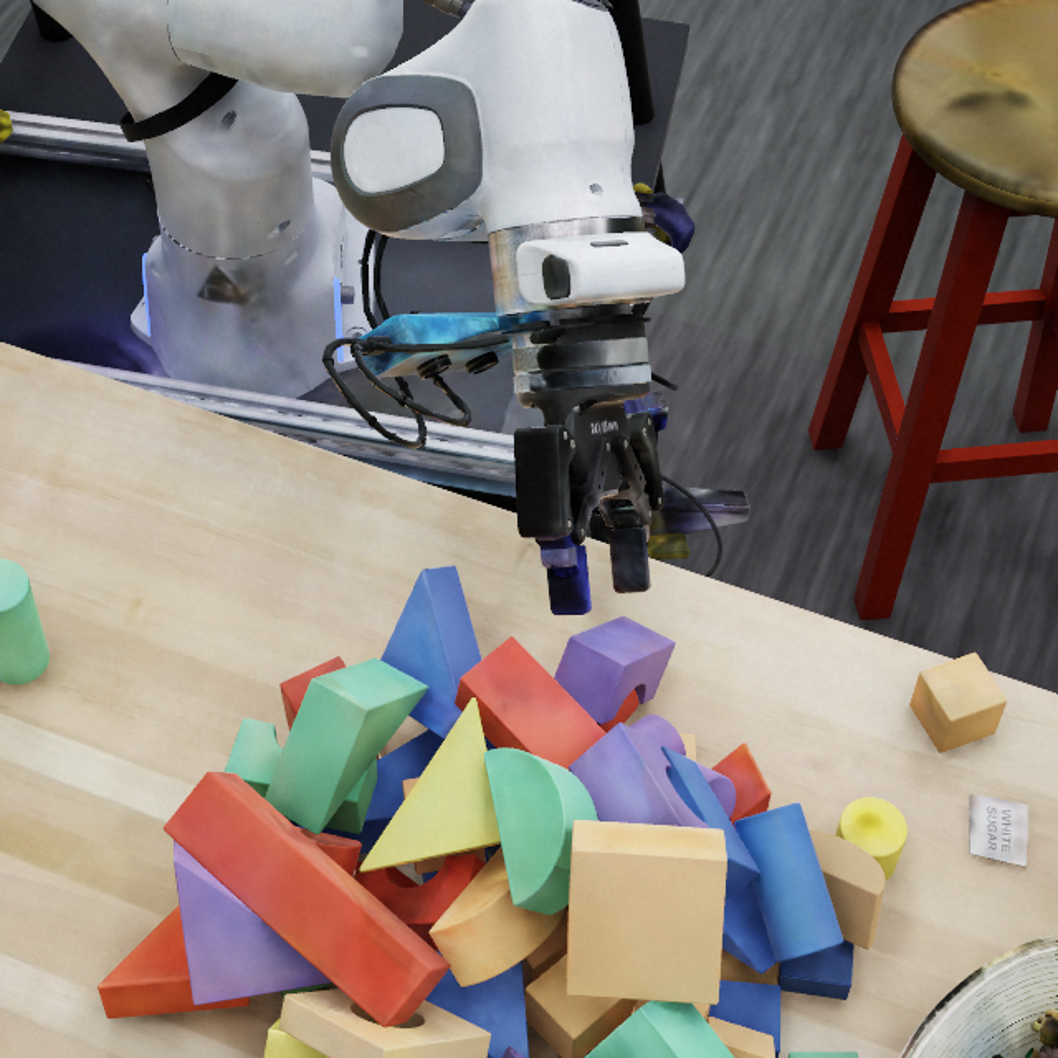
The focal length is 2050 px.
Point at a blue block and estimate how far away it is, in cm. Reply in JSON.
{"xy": [805, 915], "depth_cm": 104.3}
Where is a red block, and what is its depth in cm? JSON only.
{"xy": [351, 961], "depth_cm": 99.1}
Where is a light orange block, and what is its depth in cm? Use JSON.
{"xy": [650, 885], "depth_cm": 96.7}
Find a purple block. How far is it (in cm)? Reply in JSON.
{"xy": [592, 668], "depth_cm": 113.0}
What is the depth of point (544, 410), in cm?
112.3
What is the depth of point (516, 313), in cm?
113.6
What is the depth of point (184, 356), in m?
1.507
